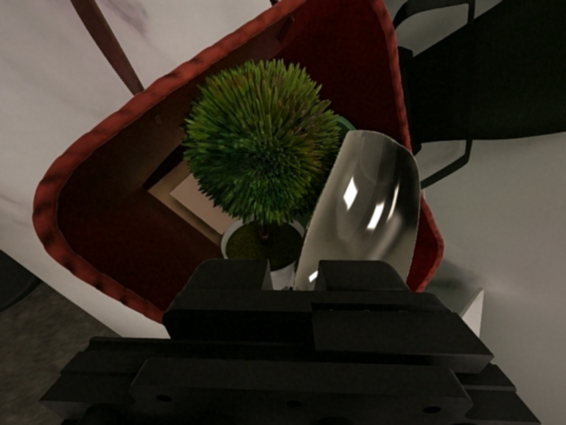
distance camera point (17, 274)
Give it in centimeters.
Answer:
About 53.8 centimeters.
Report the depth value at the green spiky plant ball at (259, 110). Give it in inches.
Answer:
About 3.8 inches.
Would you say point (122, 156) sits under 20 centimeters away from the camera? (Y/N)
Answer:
Y.
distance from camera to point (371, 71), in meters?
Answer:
About 0.167 meters.
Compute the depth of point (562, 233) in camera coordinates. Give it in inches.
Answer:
About 31.4 inches.
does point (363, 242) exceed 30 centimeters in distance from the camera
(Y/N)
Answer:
N.
